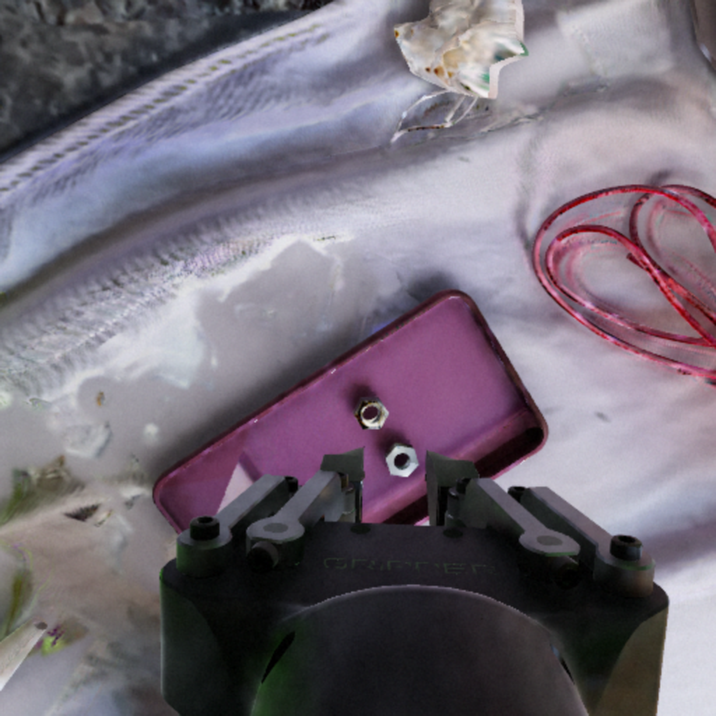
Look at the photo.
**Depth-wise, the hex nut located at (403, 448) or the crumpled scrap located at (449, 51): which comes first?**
Looking at the hex nut located at (403, 448) and the crumpled scrap located at (449, 51), what sits nearer the lens is the crumpled scrap.

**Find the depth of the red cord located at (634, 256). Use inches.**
Relative to the camera, the red cord located at (634, 256) sits at a depth of 10.4in.

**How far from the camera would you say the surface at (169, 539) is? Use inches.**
The distance from the camera to the surface at (169, 539) is 11.0in.

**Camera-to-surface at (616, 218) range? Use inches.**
From the viewpoint of this photo, the surface at (616, 218) is 11.0in away.

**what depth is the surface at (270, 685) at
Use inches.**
The distance from the camera to the surface at (270, 685) is 3.3in.

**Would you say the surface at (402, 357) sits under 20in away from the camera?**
Yes.

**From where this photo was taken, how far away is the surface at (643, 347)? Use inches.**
Seen from the camera, the surface at (643, 347) lies at a depth of 11.4in.

